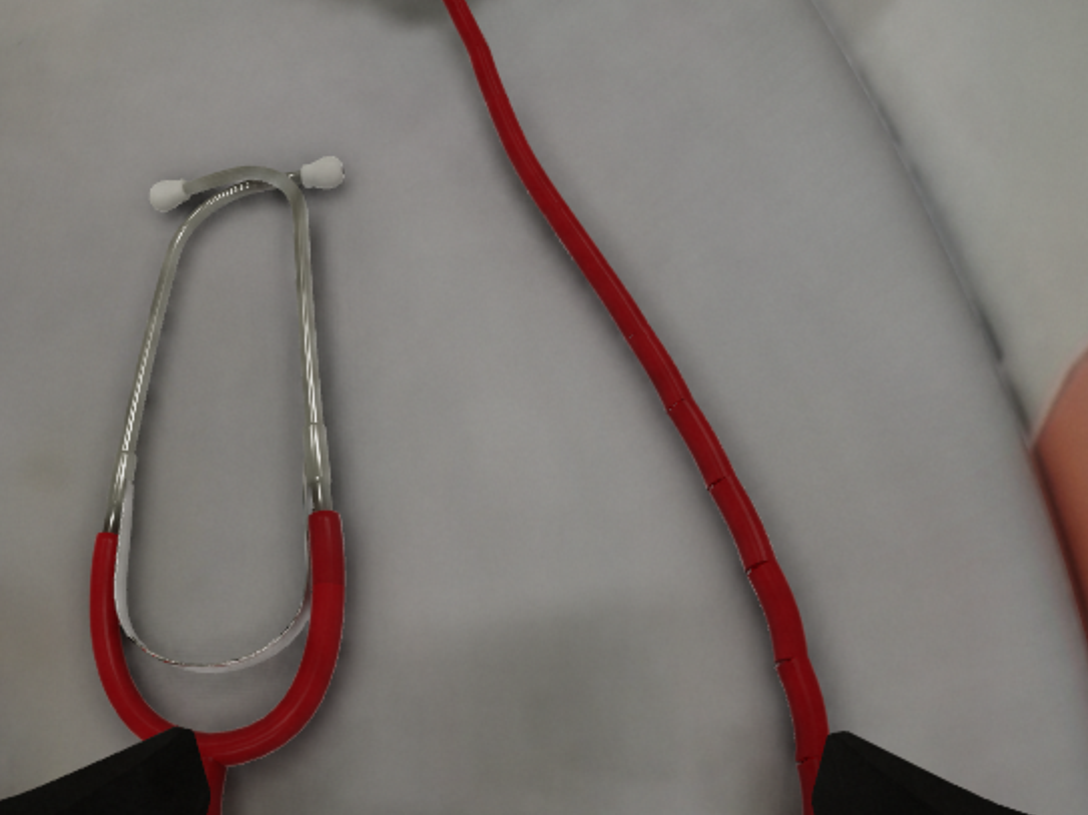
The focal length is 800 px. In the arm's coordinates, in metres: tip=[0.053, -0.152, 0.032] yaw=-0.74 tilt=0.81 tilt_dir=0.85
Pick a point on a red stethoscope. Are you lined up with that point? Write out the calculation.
Red stethoscope: at (299, 699)
Spot straight below the gripper: (521, 795)
Offset right in the picture ≈ -0.051 m
Offset up in the picture ≈ 0.020 m
Picture right, in the arm's axes = (cos(yaw), sin(yaw)) = (cos(-0.74), sin(-0.74)) = (0.738, -0.674)
Picture up, in the arm's axes = (-sin(yaw), cos(yaw)) = (0.674, 0.738)
Move = offset right × picture right + offset up × picture up = -0.051 × (0.738, -0.674) + 0.020 × (0.674, 0.738) = (-0.024, 0.049) m
New position = tip + move = (0.053, -0.152) + (-0.024, 0.049) = (0.029, -0.103) m
Length of the move = √((-0.024)² + 0.049²) = 0.055 m
Lined up (within 0.02 m)? 0.055 ≥ 0.02, so no
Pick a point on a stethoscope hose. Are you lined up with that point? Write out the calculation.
Stethoscope hose: at (754, 535)
Spot straight below the gripper: (521, 795)
Offset right in the picture ≈ 0.056 m
Offset up in the picture ≈ 0.059 m
Picture right, in the arm's axes = (cos(yaw), sin(yaw)) = (cos(-0.74), sin(-0.74)) = (0.738, -0.674)
Picture up, in the arm's axes = (-sin(yaw), cos(yaw)) = (0.674, 0.738)
Move = offset right × picture right + offset up × picture up = 0.056 × (0.738, -0.674) + 0.059 × (0.674, 0.738) = (0.081, 0.006) m
New position = tip + move = (0.053, -0.152) + (0.081, 0.006) = (0.134, -0.146) m
Length of the move = √(0.081² + 0.006²) = 0.081 m
Lined up (within 0.02 m)? 0.081 ≥ 0.02, so no
